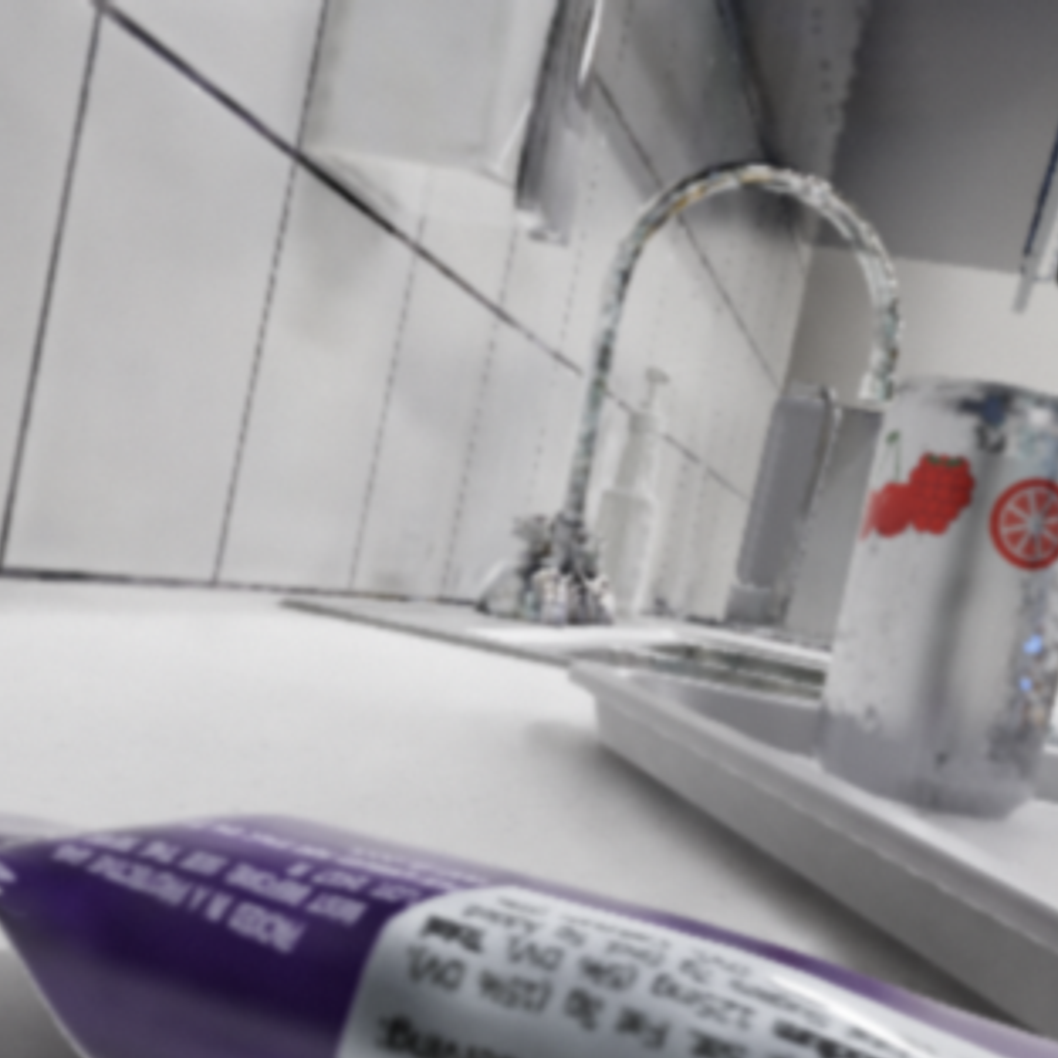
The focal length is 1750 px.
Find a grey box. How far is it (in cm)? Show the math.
Pixel: (785, 441)
Edge pixels: (758, 587), (802, 395)
Size in pixels = √((802 - 758)² + (587 - 395)²) = 197 px
Actual size ≈ 24.9 cm
Distance = focal length · actual size / size in pixels = 1750 · 24.9 / 197 = 221.2 cm
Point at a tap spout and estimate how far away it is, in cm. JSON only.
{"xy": [850, 221], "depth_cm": 119.5}
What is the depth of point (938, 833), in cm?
24.5
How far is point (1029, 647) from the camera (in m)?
0.428
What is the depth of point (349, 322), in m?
0.917
